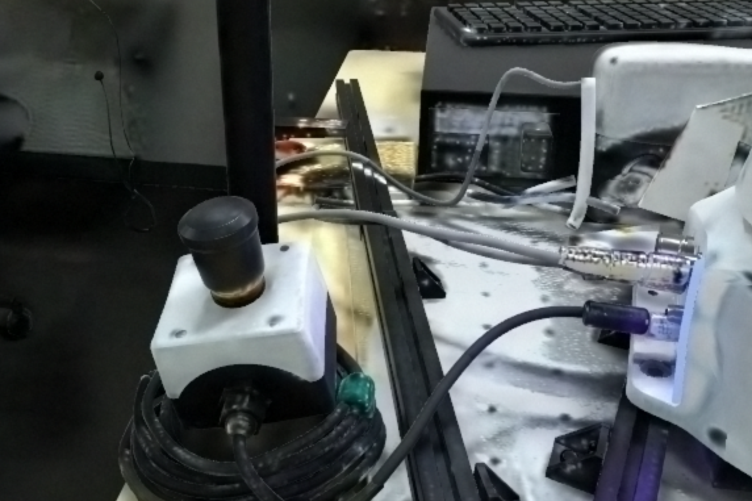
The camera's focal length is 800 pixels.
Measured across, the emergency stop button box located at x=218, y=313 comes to 9.7 cm.
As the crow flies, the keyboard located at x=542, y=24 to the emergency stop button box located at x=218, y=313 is 61.2 cm.
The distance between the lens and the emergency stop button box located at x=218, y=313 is 38.3 cm.
